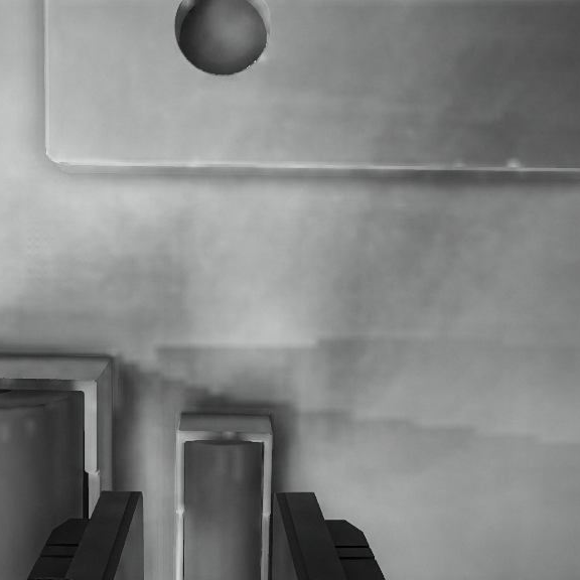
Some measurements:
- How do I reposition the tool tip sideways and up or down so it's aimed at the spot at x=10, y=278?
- 4.0 cm to the left / 4.4 cm up
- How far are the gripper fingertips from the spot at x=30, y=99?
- about 9.3 cm
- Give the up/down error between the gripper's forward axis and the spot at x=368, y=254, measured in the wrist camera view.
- 4.9 cm up
